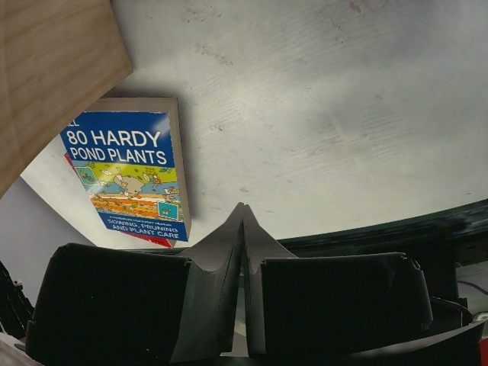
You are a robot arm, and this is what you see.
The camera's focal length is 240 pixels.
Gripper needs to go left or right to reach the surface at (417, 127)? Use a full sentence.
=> Relative to the end effector, the surface at (417, 127) falls on the right.
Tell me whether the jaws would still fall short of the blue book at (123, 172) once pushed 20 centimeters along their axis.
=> no
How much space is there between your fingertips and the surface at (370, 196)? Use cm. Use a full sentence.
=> The distance separating the surface at (370, 196) from the fingertips is 15.7 centimeters.
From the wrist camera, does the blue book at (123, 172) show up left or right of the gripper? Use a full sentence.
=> With respect to the fingers, the blue book at (123, 172) is located on the left.
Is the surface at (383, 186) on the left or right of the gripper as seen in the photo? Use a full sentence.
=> Compared with the jaws, the surface at (383, 186) is off to the right.
